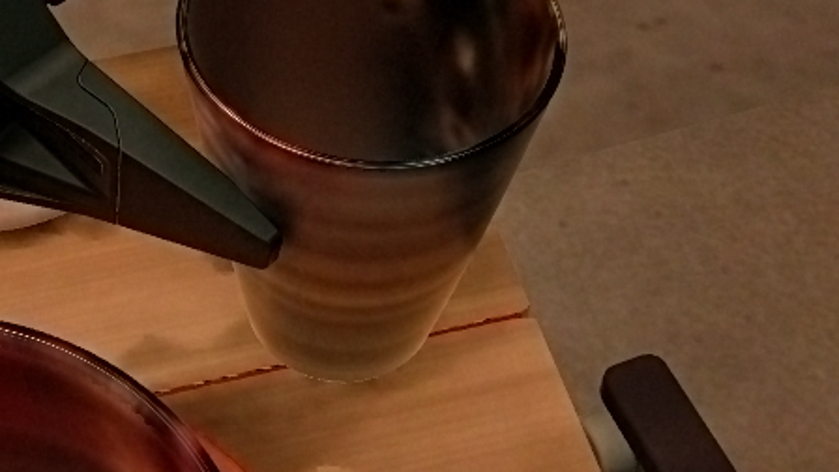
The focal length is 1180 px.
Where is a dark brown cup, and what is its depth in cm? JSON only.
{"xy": [381, 177], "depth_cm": 20.7}
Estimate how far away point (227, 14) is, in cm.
24.8
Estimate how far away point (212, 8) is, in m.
0.241
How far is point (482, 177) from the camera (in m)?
0.218
